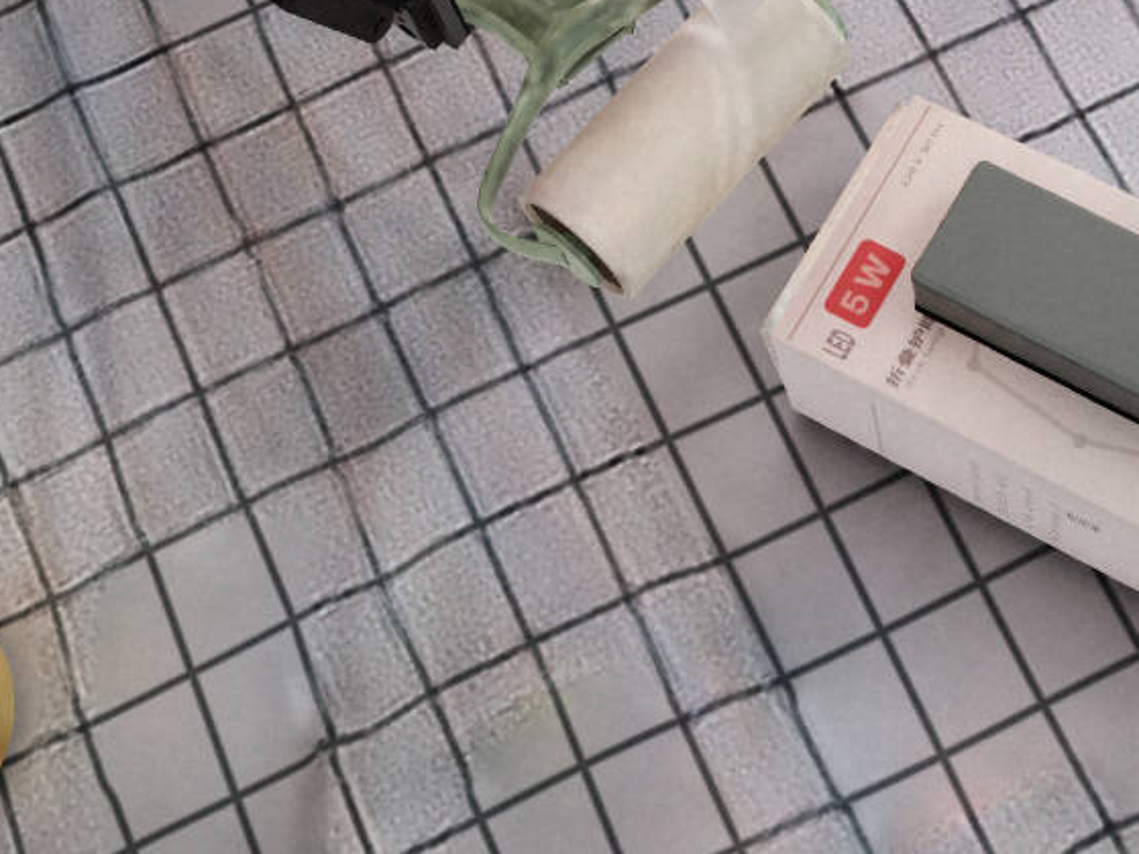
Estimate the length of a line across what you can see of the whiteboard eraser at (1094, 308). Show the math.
Physical size ≈ 5.4 cm
Edges: (1058, 382), (1133, 232)
Size in the image = √((1133 − 1058)² + (382 − 232)²) = 168 px
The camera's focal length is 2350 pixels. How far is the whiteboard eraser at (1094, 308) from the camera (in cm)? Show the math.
Depth = focal length × physical size ÷ size in the image = 2350 × 5.4 ÷ 168 = 75.5 cm
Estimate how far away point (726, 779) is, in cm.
79.2
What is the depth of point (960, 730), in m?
0.792
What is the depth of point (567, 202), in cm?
66.6
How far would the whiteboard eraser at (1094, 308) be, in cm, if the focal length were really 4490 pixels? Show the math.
Depth = focal length × physical size ÷ size in the image = 4490 × 5.4 ÷ 168 = 144.3 cm
